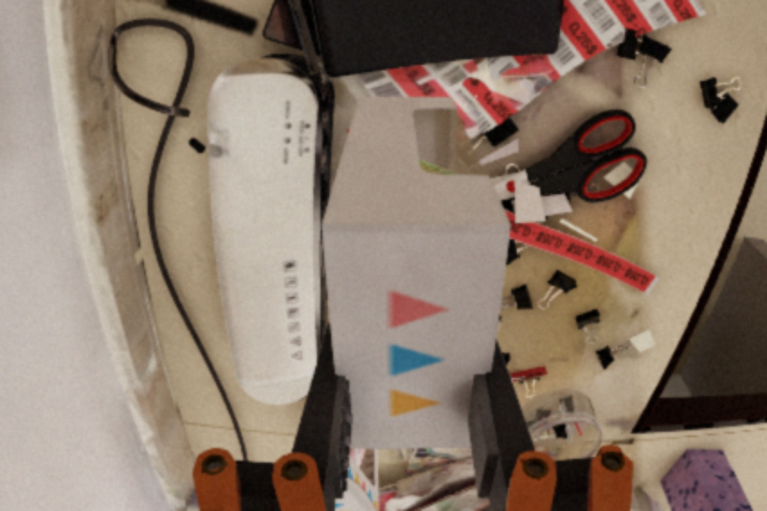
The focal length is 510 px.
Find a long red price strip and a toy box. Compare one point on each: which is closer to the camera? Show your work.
Long red price strip: pixel (539, 231), depth ≈ 44.2 cm
Toy box: pixel (436, 276), depth ≈ 12.3 cm
Compare the depths: 12.3 < 44.2
Answer: toy box
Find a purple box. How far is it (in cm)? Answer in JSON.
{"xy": [713, 479], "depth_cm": 60.1}
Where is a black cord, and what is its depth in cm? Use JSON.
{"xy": [148, 22], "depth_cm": 33.6}
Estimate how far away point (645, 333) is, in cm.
52.1
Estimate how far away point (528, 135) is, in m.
0.41
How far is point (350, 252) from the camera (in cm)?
12.0
